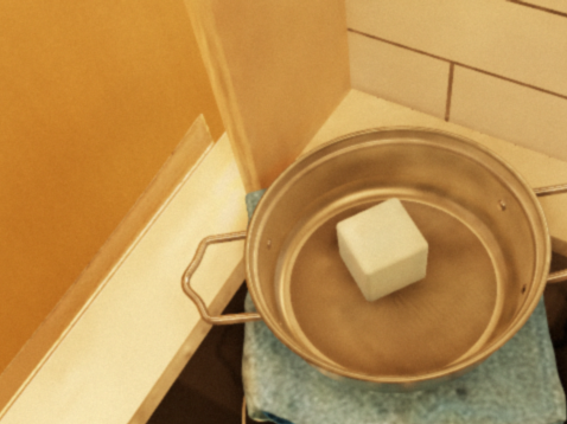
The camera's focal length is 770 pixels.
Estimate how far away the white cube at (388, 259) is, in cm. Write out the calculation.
Actual size ~ 3.2 cm
Endpoints: (365, 209), (401, 287)
Size in the image = sqrt((401 - 365)**2 + (287 - 209)**2) = 86 px
Distance from the camera = focal length * actual size / size in the image = 770 * 3.2 / 86 = 28.7 cm
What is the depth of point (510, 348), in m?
0.27
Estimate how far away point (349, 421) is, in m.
0.27
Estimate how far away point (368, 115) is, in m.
0.34
